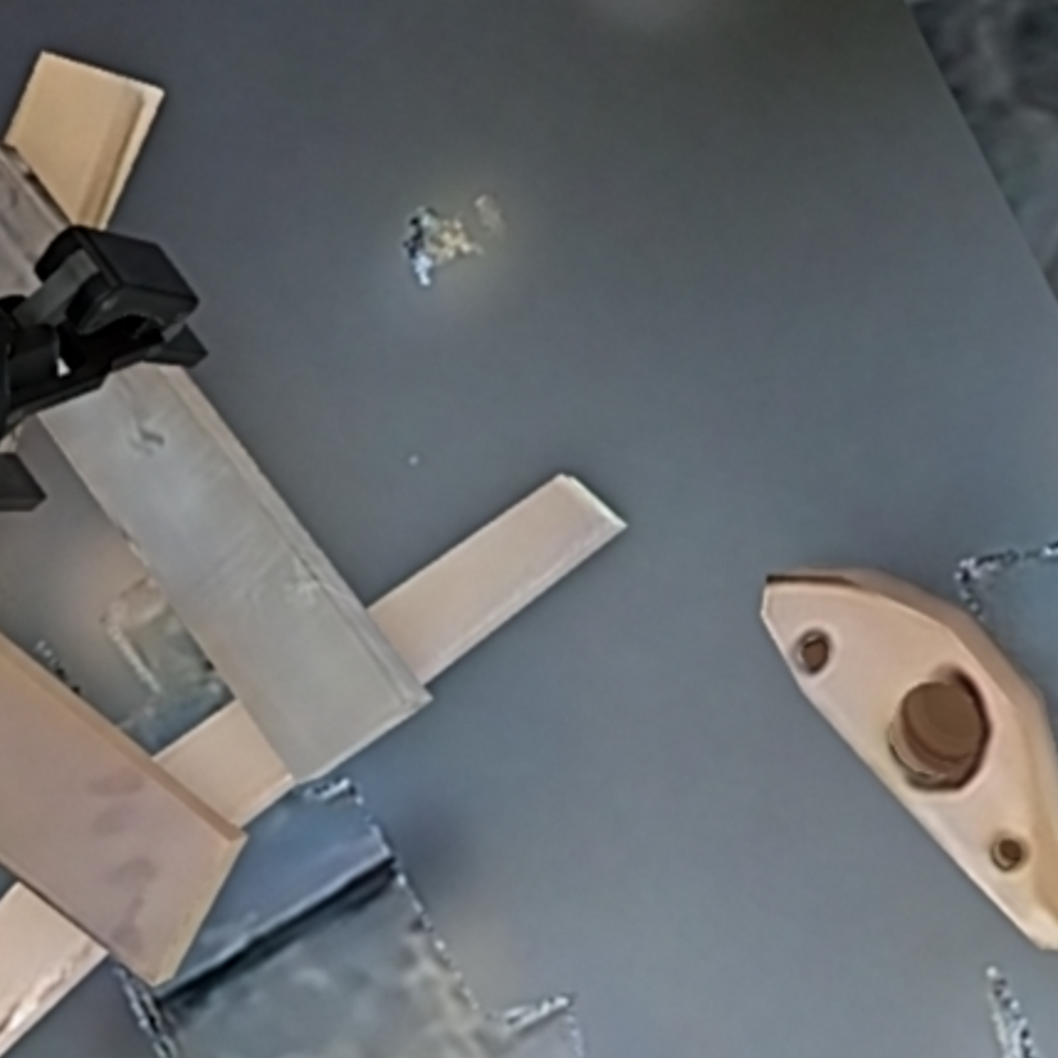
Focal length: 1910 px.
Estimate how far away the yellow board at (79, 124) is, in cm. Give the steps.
Physical span ~ 5.1 cm
Opposite edges: (51, 192), (102, 72)
Span in the image = sqrt((102 - 51)**2 + (192 - 72)**2) = 130 px
Depth = focal length * physical span / span in the image = 1910 * 5.1 / 130 = 74.9 cm
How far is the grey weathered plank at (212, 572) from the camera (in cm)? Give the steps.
Physical span ~ 5.3 cm
Opposite edges: (169, 603), (294, 515)
Span in the image = sqrt((294 - 169)**2 + (603 - 515)**2) = 153 px
Depth = focal length * physical span / span in the image = 1910 * 5.3 / 153 = 66.2 cm
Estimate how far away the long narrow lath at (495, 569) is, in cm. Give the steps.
Physical span ~ 9.2 cm
Opposite edges: (394, 647), (592, 496)
Span in the image = sqrt((592 - 394)**2 + (647 - 496)**2) = 249 px
Depth = focal length * physical span / span in the image = 1910 * 9.2 / 249 = 70.6 cm
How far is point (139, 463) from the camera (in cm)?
70.0
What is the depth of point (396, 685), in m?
0.671
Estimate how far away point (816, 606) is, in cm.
58.7
